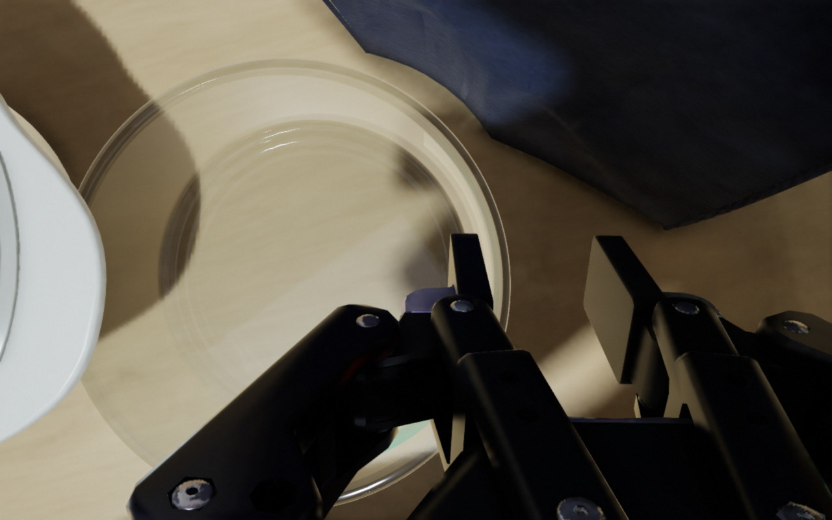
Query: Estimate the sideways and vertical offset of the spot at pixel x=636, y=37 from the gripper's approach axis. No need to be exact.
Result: Aligning the claw with the spot at pixel x=636, y=37 in the tool frame takes 2 cm to the right and 6 cm up.
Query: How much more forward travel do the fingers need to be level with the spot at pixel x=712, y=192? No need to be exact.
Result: The fingertips would draw even with the spot at pixel x=712, y=192 after a forward move of 4 cm.
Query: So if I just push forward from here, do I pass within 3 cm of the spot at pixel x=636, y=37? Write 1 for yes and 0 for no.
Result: 0
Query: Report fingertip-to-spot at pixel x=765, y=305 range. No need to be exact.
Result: Right now, the spot at pixel x=765, y=305 is 16 cm from the gripper tips.
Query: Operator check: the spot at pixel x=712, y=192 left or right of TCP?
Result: In this image, the spot at pixel x=712, y=192 sits on the gripper's right.
